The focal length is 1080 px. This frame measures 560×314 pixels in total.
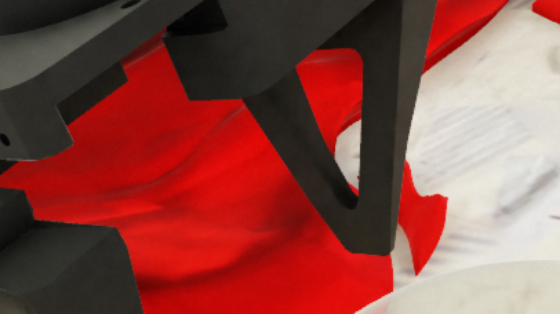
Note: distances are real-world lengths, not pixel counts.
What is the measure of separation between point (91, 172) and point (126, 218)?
44mm

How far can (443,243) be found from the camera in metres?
0.361

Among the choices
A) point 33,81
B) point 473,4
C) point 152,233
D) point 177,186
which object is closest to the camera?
point 33,81

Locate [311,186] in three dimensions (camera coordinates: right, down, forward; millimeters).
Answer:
(8, 8, 285)

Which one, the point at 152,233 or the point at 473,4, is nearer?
the point at 152,233

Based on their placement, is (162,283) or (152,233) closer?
(162,283)

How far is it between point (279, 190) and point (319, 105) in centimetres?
4.2

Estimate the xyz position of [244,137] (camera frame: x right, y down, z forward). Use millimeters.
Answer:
(-13, -8, 408)

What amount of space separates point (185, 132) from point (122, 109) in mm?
39

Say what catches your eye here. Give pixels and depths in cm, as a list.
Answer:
- red fabric scrap (420, 212): 36.4 cm

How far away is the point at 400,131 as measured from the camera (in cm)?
26.0

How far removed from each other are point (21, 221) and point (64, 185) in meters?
0.222

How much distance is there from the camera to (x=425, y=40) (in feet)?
0.836

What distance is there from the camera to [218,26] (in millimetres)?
203

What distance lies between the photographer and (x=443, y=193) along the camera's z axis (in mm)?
382

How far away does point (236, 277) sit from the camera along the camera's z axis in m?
0.338

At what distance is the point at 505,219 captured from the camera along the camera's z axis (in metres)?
0.365

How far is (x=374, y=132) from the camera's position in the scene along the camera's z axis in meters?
0.262
